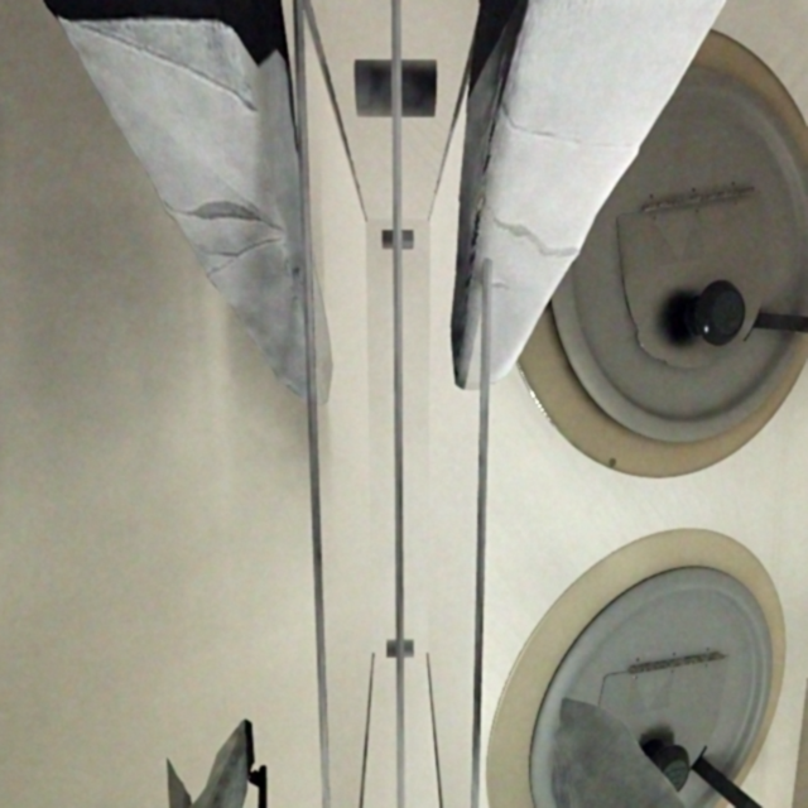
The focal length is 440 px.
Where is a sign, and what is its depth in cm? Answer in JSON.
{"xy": [360, 104], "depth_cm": 4.9}
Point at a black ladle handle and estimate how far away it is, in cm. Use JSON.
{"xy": [732, 792], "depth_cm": 35.9}
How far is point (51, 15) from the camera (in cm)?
18.6
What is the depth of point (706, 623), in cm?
35.9
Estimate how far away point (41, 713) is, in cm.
21.5
